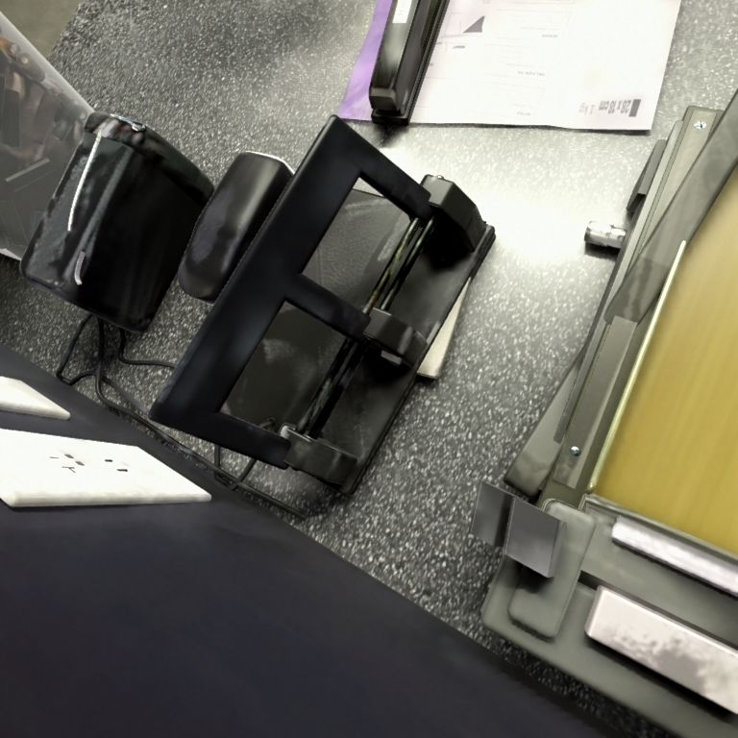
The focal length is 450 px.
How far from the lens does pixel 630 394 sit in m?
0.278

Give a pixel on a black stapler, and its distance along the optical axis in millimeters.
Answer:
(401,31), 391 millimeters

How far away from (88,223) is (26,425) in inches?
6.77

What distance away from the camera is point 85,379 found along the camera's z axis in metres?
0.462

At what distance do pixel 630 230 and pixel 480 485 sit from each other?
0.702 ft

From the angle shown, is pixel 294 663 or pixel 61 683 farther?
pixel 294 663

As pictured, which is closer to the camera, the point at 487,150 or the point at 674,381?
the point at 674,381

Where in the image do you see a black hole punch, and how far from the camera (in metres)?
(323, 351), 0.383 metres

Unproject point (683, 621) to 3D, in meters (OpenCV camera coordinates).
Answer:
(0.159, 0.128, 0.230)

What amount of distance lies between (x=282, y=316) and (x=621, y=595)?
31.3 cm

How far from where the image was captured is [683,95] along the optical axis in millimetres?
362

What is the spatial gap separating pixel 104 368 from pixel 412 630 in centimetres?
38.0

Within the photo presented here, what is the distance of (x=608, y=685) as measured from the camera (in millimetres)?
237

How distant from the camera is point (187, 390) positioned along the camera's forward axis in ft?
0.911

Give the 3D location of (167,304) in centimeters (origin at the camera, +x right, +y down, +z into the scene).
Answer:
(-20.2, -6.5, 45.5)

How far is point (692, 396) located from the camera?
268mm

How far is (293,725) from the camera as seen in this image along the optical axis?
158mm

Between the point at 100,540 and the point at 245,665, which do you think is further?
the point at 100,540

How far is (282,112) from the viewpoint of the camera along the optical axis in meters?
0.471

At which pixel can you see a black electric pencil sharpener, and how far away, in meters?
(95, 236), 0.379 meters
